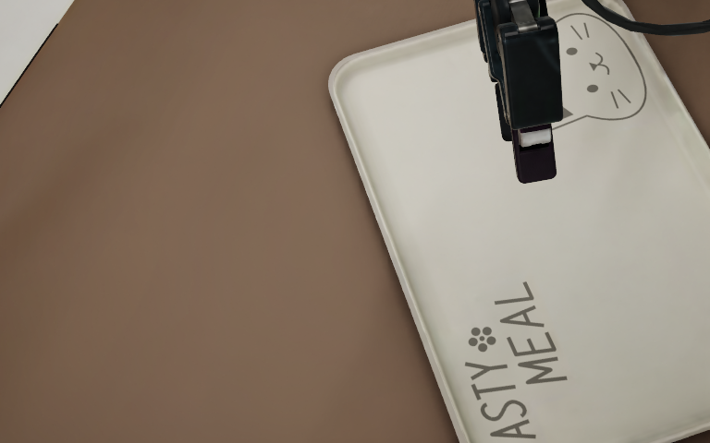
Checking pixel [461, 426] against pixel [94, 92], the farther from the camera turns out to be pixel [94, 92].
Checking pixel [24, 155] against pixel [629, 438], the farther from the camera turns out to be pixel [24, 155].
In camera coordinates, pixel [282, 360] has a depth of 690 mm.
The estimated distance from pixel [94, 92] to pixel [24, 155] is 80 mm.
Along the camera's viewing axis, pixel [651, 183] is 738 mm out.
